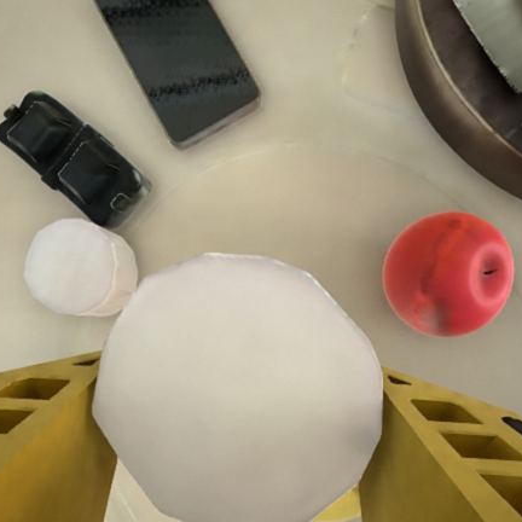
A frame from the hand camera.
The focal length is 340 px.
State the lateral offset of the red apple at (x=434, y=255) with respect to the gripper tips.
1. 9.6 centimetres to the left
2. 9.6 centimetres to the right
2. 9.6 centimetres to the right
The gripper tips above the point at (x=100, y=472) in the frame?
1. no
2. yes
2. yes
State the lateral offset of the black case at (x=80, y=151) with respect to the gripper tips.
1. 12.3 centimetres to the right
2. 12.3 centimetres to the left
2. 12.3 centimetres to the left
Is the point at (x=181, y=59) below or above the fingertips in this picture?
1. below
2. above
2. above
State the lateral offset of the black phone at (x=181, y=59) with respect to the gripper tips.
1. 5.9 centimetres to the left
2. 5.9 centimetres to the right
1. 5.9 centimetres to the left
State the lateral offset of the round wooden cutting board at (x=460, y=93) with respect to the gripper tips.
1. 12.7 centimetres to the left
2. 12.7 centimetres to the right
2. 12.7 centimetres to the right
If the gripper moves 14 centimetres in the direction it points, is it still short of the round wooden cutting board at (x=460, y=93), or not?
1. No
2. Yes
2. Yes
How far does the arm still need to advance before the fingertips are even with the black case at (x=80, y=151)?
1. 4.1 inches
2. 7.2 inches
2. 7.2 inches
